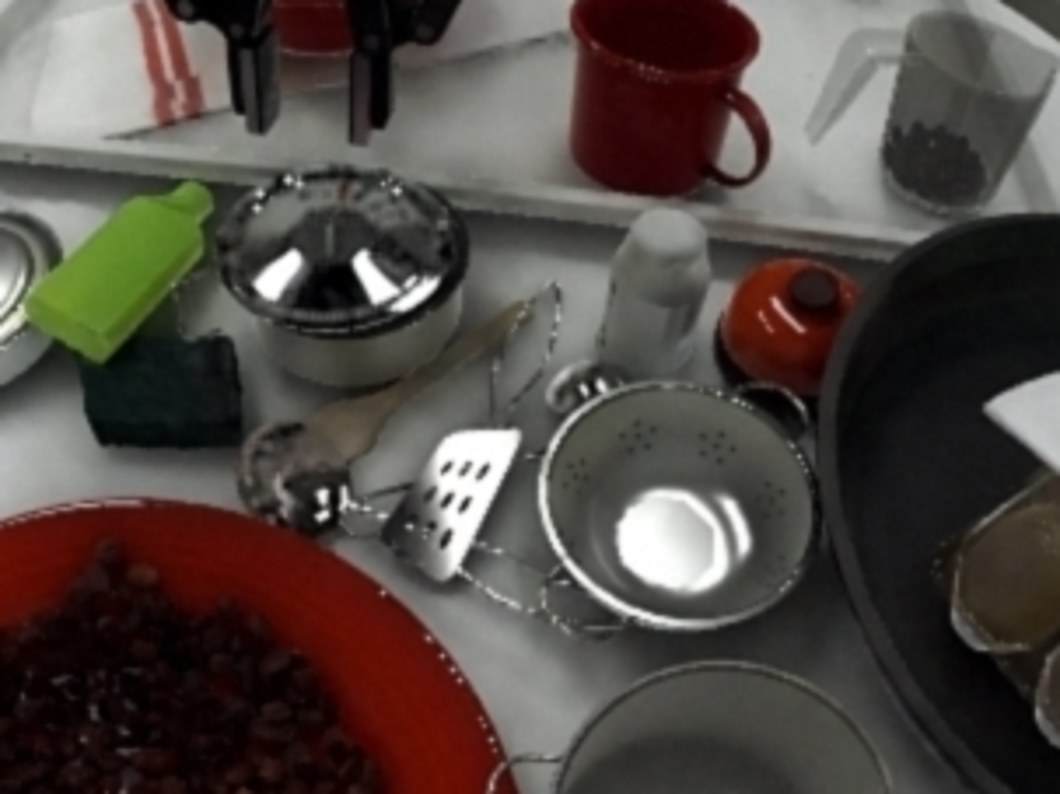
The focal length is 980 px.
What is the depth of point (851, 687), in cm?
31.6
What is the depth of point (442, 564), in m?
0.331
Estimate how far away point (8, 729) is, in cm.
26.4
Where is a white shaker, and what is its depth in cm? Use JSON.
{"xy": [655, 323], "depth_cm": 37.9}
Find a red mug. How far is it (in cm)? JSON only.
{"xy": [659, 96], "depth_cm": 43.0}
